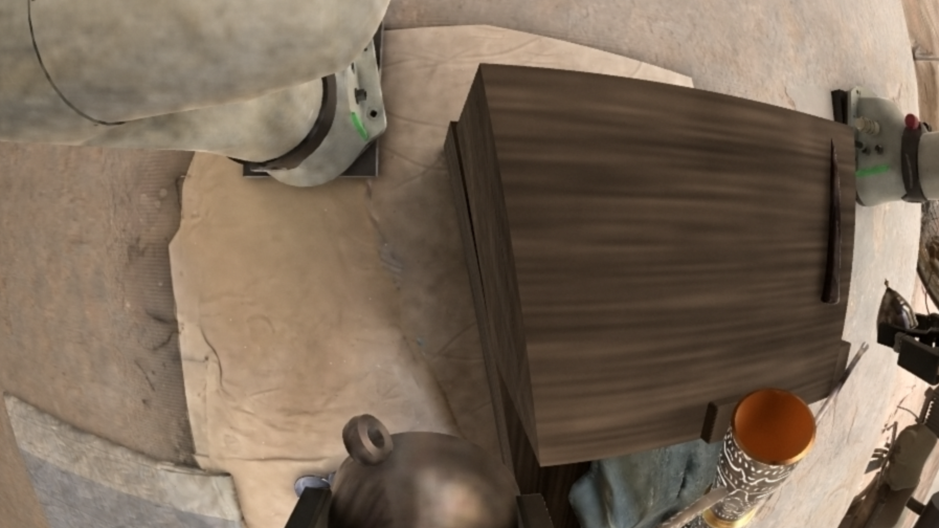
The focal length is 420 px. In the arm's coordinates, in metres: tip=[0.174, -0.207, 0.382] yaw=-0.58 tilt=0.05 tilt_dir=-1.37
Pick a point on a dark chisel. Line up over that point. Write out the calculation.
Dark chisel: at (832, 277)
Where the gripper would land: (427, 270)
Offset right in the image ≈ 0.252 m
Offset up in the image ≈ 0.039 m
Image right, in the arm's axes = (cos(yaw), sin(yaw)) = (cos(-0.58), sin(-0.58)) = (0.836, -0.548)
Image up, in the arm's axes = (-sin(yaw), cos(yaw)) = (0.548, 0.836)
Move = offset right × image right + offset up × image up = 0.252 × (0.836, -0.548) + 0.039 × (0.548, 0.836) = (0.232, -0.105) m
Goal = tip + move = (0.174, -0.207) + (0.232, -0.105) = (0.406, -0.312) m
Distance to move = √(0.232² + (-0.105)²) = 0.255 m
Lined up already (within 0.02 m)? 0.255 ≥ 0.02, so no
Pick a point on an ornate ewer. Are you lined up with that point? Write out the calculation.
Ornate ewer: at (769, 430)
Where the gripper would land: (427, 270)
Offset right in the image ≈ 0.182 m
Offset up in the image ≈ -0.036 m
Image right, in the arm's axes = (cos(yaw), sin(yaw)) = (cos(-0.58), sin(-0.58)) = (0.836, -0.548)
Image up, in the arm's axes = (-sin(yaw), cos(yaw)) = (0.548, 0.836)
Move = offset right × image right + offset up × image up = 0.182 × (0.836, -0.548) + (-0.036) × (0.548, 0.836) = (0.132, -0.130) m
Goal = tip + move = (0.174, -0.207) + (0.132, -0.130) = (0.306, -0.337) m
Distance to move = √(0.132² + (-0.130)²) = 0.185 m
Lined up (within 0.02 m)? 0.185 ≥ 0.02, so no
